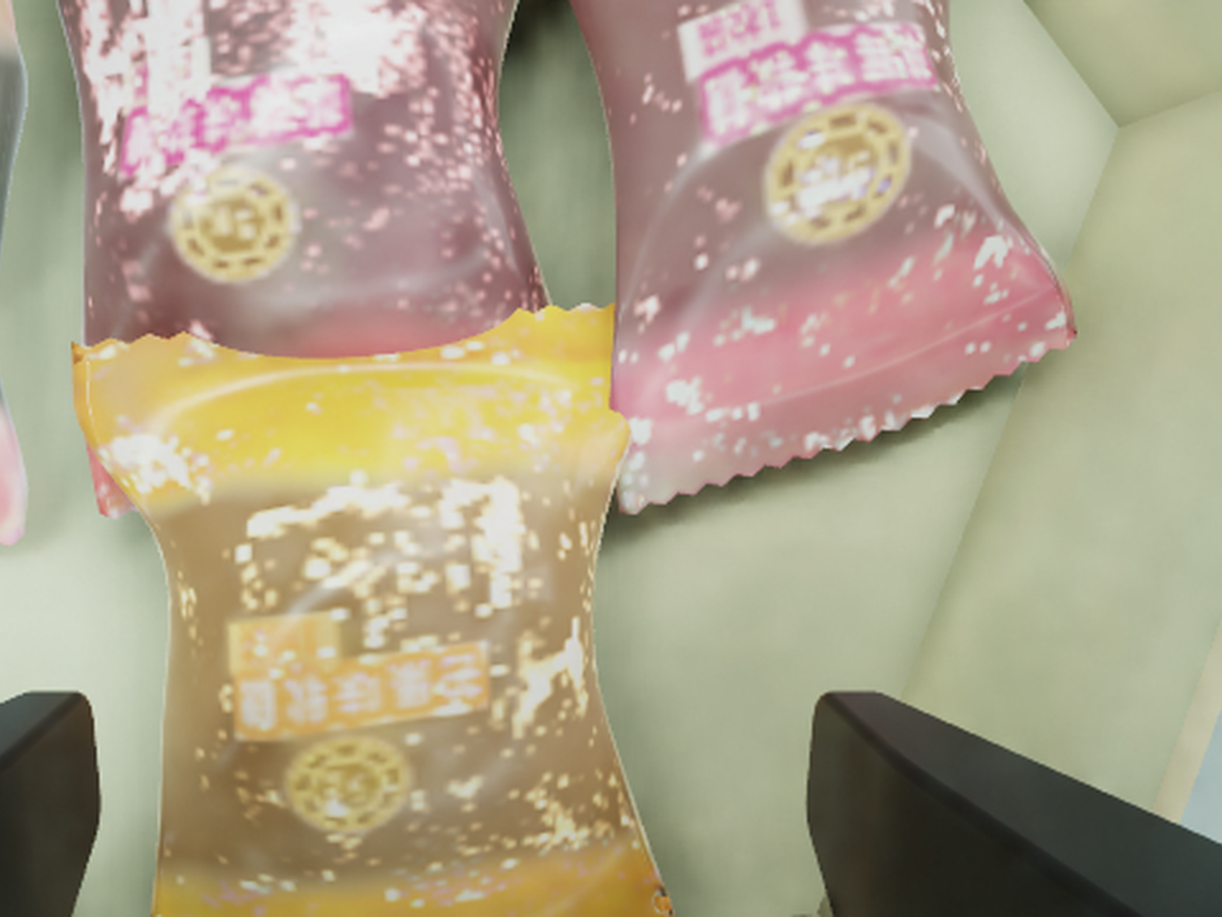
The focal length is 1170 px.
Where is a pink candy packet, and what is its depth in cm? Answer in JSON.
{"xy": [843, 217], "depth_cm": 11.2}
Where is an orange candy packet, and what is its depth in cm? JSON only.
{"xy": [459, 528], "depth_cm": 10.7}
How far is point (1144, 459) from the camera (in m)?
0.120
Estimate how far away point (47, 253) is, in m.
0.133
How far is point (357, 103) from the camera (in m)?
0.108
